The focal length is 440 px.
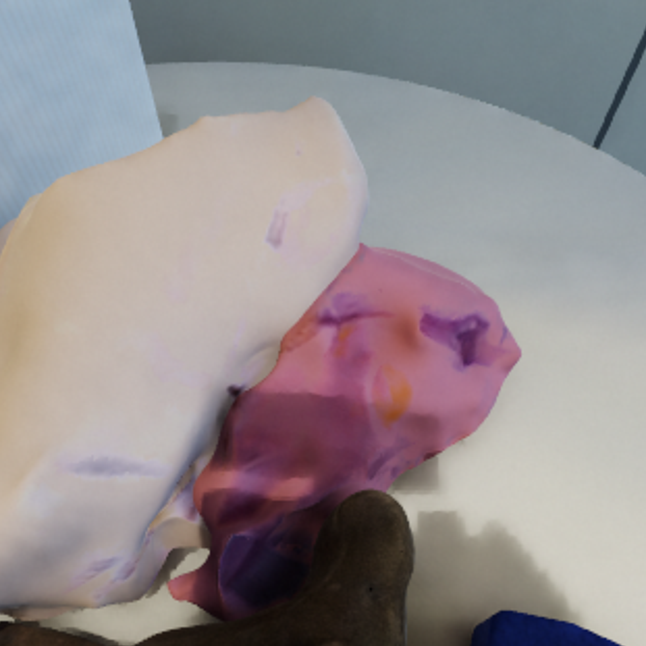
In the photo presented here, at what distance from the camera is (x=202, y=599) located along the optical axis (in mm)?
146

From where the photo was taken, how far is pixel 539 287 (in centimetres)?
34.2

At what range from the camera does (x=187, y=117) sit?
0.547 metres

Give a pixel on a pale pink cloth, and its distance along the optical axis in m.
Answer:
(129, 277), 0.180 m

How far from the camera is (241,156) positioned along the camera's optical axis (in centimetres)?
21.8

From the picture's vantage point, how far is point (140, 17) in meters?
0.915

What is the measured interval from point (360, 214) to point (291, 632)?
0.185m

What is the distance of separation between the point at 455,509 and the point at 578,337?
163 millimetres

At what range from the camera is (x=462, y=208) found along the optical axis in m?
0.420

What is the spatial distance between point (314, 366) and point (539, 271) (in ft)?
0.783

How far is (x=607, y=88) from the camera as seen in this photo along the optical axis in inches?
30.63

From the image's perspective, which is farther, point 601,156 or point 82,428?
point 601,156

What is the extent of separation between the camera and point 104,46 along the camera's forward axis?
383mm

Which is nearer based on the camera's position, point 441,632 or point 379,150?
point 441,632

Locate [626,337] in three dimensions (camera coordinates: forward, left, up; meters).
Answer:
(0.302, -0.208, -0.017)

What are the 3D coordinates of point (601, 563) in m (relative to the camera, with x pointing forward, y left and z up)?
(0.185, -0.138, -0.119)

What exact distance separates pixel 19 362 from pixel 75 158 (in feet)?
0.815

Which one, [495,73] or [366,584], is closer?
[366,584]
